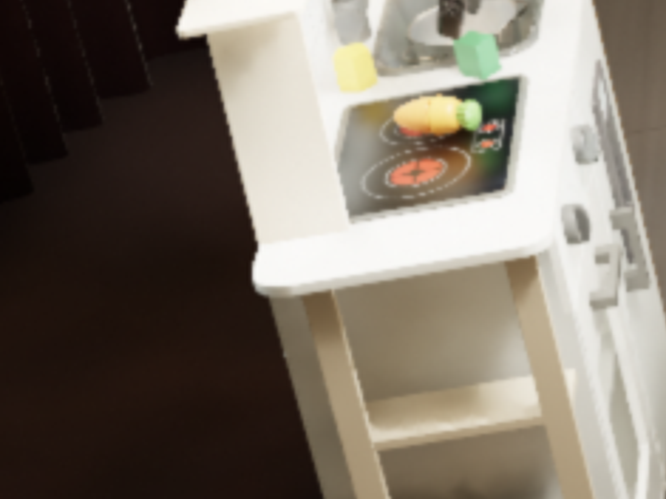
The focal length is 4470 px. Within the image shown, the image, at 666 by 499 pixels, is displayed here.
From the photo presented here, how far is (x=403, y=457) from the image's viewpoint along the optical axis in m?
4.425

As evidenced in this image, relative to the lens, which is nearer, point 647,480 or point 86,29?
point 647,480

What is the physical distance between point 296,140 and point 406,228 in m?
0.136

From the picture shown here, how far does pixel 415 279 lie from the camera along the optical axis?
14.217 feet

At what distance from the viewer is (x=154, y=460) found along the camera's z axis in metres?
5.193

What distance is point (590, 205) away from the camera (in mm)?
4570

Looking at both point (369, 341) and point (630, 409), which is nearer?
point (369, 341)

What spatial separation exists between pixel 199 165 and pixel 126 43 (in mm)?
306

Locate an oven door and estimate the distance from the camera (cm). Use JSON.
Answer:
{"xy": [607, 347], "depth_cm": 459.8}

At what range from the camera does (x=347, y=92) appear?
4.613 m

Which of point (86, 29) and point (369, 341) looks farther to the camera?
point (86, 29)

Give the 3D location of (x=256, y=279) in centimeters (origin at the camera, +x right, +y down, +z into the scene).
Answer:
(-7.3, 2.8, 426.7)

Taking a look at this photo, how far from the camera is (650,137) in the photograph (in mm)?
5676

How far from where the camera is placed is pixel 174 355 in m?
5.427

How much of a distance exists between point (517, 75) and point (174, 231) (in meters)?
1.280

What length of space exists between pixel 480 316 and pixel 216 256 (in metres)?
1.340

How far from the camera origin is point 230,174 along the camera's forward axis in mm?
5868

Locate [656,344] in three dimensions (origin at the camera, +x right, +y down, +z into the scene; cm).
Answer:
(35.2, 10.4, 488.0)
